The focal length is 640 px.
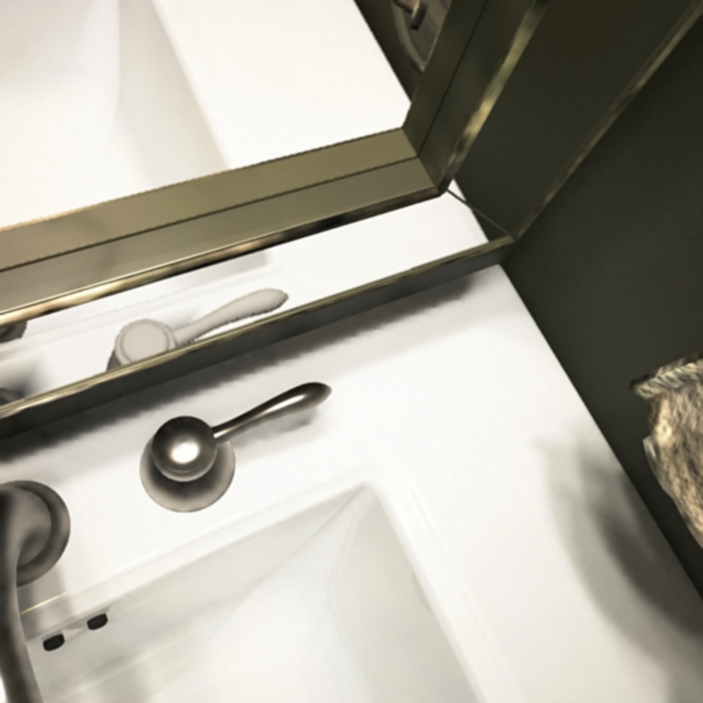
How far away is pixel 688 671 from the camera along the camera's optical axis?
0.422 metres

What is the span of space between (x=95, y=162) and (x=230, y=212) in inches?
2.42

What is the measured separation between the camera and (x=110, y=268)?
229 mm

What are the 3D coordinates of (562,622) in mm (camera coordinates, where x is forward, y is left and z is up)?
(418, -138, -177)

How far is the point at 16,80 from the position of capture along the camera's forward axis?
15.7 centimetres

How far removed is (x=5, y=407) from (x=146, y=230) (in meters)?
0.124

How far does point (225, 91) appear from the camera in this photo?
0.191m

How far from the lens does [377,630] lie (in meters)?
0.476

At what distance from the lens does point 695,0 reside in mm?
238

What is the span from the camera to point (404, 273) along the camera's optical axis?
0.365 m

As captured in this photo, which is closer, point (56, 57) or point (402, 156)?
point (56, 57)

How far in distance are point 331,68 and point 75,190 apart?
8.9 cm

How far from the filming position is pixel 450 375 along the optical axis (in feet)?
1.545

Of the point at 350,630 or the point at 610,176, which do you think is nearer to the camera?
the point at 610,176

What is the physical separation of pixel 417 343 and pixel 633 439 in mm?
168

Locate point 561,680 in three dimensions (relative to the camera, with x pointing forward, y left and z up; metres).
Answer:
(0.404, -0.133, -0.208)

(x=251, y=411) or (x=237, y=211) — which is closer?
(x=237, y=211)
